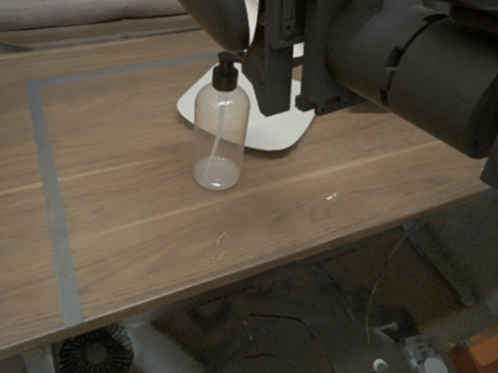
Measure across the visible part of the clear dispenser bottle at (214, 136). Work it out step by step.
Physical span ≈ 6.8 cm
Opposite edges: (193, 134), (245, 139)
Apparent span = √((245 - 193)² + (139 - 134)²) = 52 px
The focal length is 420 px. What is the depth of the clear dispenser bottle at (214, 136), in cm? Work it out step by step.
Depth = focal length × physical span / apparent span = 420 × 6.8 / 52 = 54.9 cm
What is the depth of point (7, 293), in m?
0.471
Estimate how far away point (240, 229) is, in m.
0.557
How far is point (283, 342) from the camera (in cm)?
134.9
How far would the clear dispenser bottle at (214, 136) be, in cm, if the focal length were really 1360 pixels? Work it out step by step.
Depth = focal length × physical span / apparent span = 1360 × 6.8 / 52 = 177.8 cm
